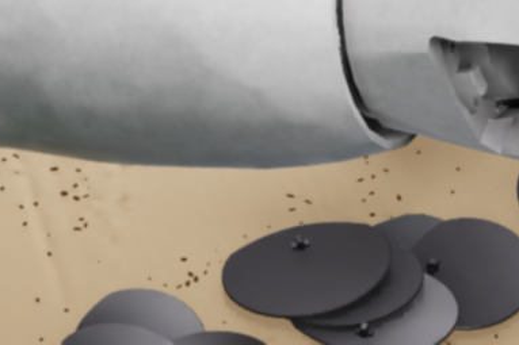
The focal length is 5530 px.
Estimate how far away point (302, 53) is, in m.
1.862
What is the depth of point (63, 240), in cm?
233.8
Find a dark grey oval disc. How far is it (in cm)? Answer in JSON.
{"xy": [297, 256], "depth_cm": 231.5}
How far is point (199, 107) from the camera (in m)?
1.886
